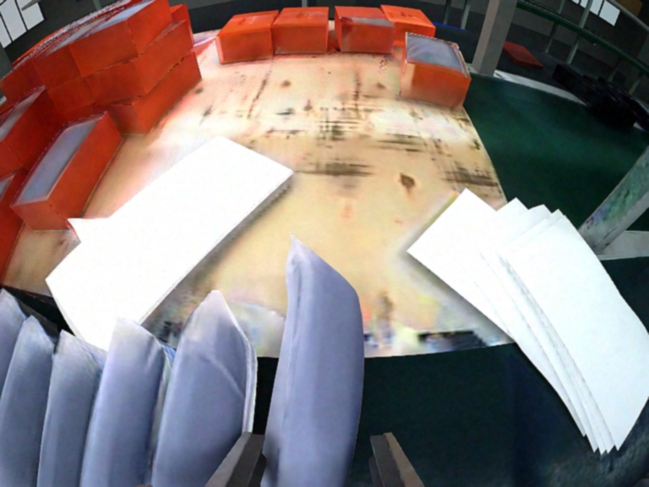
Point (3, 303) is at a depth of 15 cm.
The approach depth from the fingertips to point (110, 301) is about 8 cm.
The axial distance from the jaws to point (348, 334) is 1 cm.
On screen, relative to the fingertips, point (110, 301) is higher.
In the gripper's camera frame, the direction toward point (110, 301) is up.
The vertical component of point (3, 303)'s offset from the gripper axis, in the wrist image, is 6 cm up.
